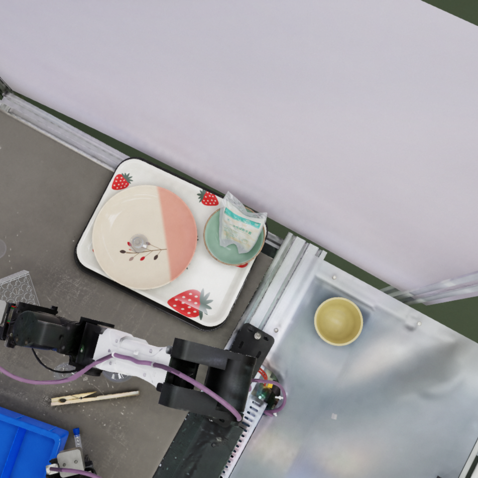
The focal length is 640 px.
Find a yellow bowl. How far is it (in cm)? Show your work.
Position in the image: (335, 312)
Edge pixels: (338, 297), (338, 346)
Size in pixels = 346 − 297 = 49 px
Actual size ≈ 9.4 cm
Depth = focal length × actual size / size in pixels = 640 × 9.4 / 49 = 122.8 cm
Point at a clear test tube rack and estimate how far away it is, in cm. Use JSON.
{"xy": [24, 292], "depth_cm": 131.0}
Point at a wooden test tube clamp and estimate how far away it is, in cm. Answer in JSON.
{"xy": [55, 403], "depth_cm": 129.4}
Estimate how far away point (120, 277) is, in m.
1.315
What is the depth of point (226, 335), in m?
1.308
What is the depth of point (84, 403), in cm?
130.3
